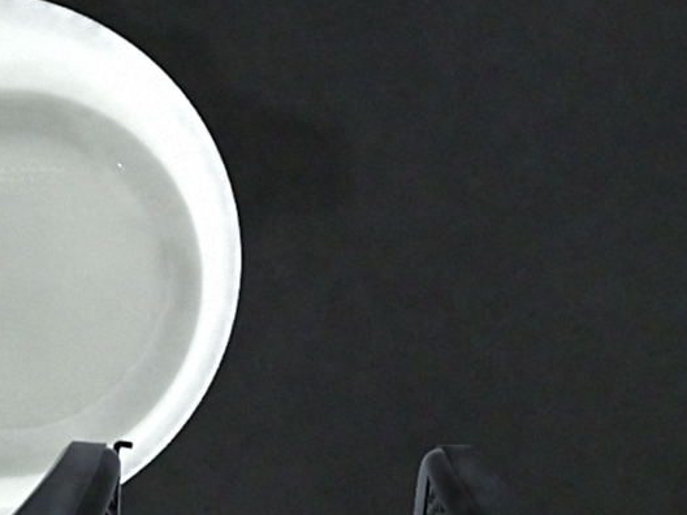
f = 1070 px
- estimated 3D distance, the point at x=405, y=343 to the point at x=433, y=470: 0.150 metres
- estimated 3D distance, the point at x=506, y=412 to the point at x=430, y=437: 0.020 metres
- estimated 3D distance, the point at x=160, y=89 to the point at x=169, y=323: 0.089 metres
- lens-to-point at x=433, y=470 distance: 0.114 metres
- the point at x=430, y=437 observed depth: 0.264 metres
